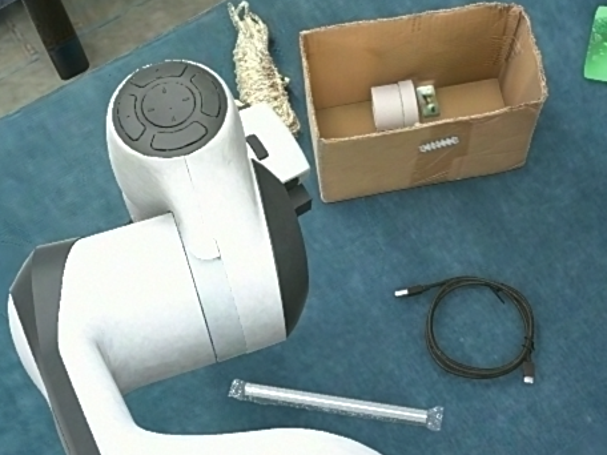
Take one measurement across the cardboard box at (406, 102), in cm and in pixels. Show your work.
True span ≈ 24.5 cm
Endpoints: (308, 118), (545, 80)
Apparent span = √((545 − 308)² + (118 − 80)²) = 240 px
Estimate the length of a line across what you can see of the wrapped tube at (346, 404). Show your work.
True span ≈ 21.5 cm
Endpoints: (231, 387), (441, 419)
Apparent span = √((441 − 231)² + (419 − 387)²) = 212 px
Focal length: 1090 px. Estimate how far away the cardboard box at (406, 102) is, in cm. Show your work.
Depth = focal length × true span / apparent span = 1090 × 24.5 / 240 = 111.3 cm
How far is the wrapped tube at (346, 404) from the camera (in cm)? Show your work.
Depth = focal length × true span / apparent span = 1090 × 21.5 / 212 = 110.5 cm
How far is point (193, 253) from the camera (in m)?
0.630
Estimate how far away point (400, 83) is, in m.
1.234
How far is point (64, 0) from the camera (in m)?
2.336
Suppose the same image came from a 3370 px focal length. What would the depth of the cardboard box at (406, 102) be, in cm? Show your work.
Depth = focal length × true span / apparent span = 3370 × 24.5 / 240 = 344.0 cm
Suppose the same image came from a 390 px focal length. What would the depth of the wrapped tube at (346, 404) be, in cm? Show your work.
Depth = focal length × true span / apparent span = 390 × 21.5 / 212 = 39.6 cm
